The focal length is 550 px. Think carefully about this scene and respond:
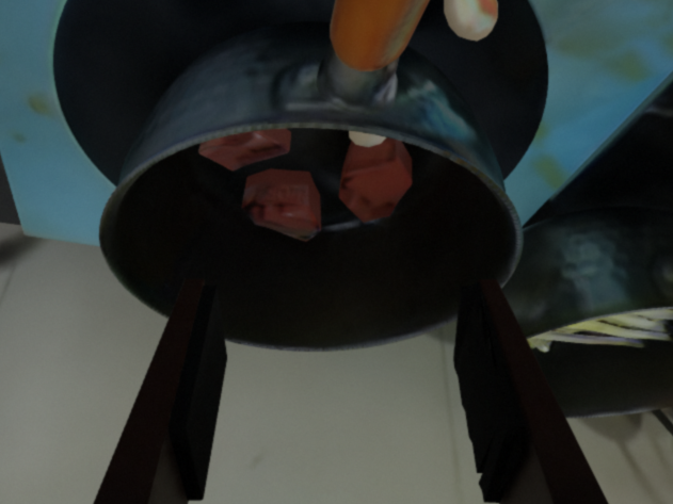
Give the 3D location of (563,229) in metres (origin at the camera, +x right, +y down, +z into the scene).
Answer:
(0.140, -0.015, 0.344)

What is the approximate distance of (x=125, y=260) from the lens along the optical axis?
0.841 feet

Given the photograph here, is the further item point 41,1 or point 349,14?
point 41,1

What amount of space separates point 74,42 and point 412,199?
0.646 feet

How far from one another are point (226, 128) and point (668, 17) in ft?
0.653

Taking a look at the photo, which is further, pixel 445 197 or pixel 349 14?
pixel 445 197

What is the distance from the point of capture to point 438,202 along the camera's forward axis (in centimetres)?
31.2

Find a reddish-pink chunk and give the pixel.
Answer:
(285, 194)

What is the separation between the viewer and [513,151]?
0.307m

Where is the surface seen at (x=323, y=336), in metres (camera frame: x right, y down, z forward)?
(-0.008, 0.048, 0.325)

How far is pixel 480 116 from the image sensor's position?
28.4 cm

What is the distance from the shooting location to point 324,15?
23.3 cm

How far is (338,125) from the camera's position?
17.7cm

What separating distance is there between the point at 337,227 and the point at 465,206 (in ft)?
0.288

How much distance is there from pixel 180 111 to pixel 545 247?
239 millimetres

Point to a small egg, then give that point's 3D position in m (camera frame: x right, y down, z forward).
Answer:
(466, 13), at (0.052, -0.096, 0.214)

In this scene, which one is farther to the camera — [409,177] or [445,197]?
[445,197]

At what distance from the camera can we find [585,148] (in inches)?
12.02

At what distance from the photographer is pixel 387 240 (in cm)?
33.6
